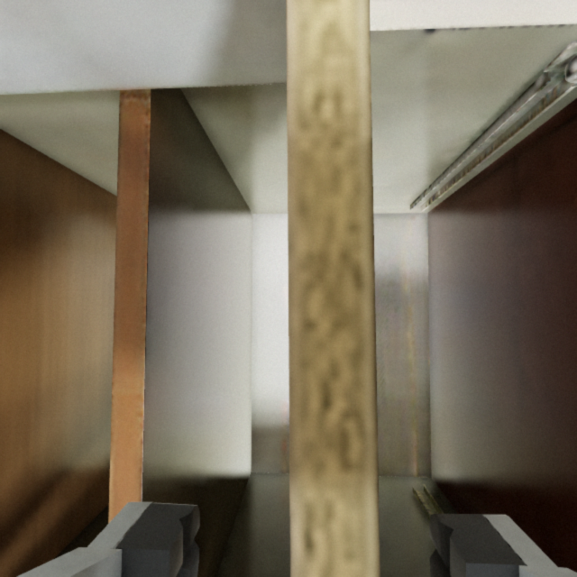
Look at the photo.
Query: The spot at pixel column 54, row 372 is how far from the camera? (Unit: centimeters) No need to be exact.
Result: It's 32 cm away.
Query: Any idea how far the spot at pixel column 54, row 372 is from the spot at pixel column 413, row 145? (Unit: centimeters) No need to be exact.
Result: That's roughly 36 cm.
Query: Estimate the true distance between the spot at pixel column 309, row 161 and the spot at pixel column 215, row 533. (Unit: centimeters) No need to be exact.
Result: ~32 cm
